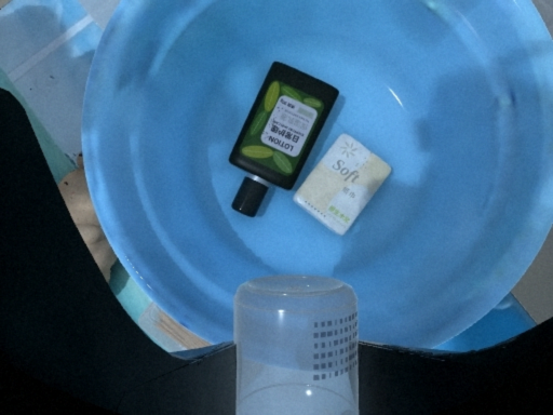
The soft tissue pack seen at x=341, y=174 has a depth from the camera of 239 millimeters.
The estimated depth of the black lotion bottle seen at x=272, y=134 from the camera is 236 millimeters.
The z-distance from the camera to the spot at pixel x=46, y=185 is 22 millimeters.
The direct distance between the black lotion bottle seen at x=272, y=134 and the soft tissue pack seen at x=341, y=174 works out to 60 millimeters.
Relative to the camera, the spot at pixel x=406, y=256 sits at a depth of 218 millimeters.
The distance from the spot at pixel x=364, y=329 to the spot at pixel x=46, y=185 is 179 millimeters.
The spot at pixel x=260, y=45 lies at roughly 250 millimeters from the camera.
